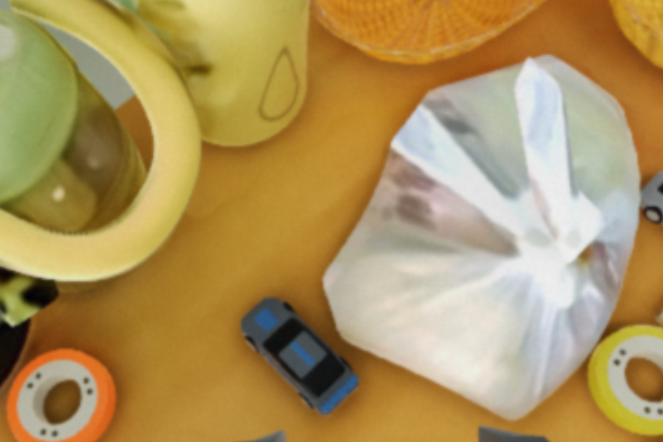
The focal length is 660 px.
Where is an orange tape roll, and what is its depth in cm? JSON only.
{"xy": [59, 437], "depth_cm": 32.9}
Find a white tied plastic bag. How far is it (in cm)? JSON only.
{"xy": [521, 242], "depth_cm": 29.5}
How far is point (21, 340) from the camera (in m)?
0.34
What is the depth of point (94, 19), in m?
0.28
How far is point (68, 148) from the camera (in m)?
0.31
